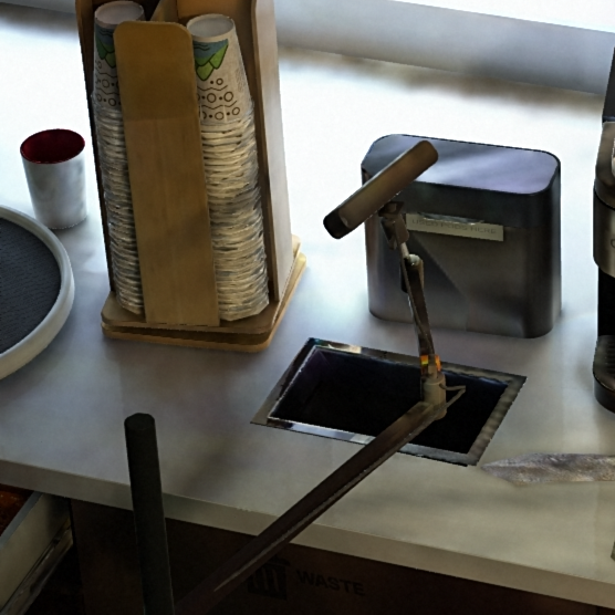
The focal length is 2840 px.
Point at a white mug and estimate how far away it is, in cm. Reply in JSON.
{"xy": [60, 208], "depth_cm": 378.0}
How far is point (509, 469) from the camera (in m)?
3.347
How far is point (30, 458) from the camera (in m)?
3.380
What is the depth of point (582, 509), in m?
3.289
